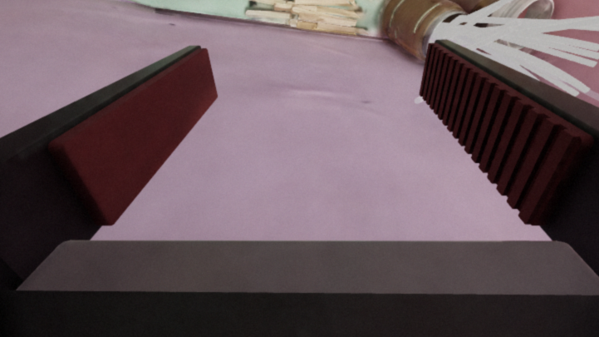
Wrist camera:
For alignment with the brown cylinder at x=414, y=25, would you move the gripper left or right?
right

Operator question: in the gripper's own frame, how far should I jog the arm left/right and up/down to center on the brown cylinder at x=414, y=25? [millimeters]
147 to the right / 35 down

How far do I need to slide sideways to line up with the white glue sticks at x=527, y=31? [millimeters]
246 to the right

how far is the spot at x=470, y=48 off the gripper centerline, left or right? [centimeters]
21.1 to the right

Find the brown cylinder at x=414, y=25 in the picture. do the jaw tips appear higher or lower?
lower

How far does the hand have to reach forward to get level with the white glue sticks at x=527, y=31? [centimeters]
21.5

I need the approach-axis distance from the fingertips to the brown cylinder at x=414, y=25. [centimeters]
31.6

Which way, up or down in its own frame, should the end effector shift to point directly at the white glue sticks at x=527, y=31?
down

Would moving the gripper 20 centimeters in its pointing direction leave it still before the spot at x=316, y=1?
yes

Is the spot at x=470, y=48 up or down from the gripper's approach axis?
down

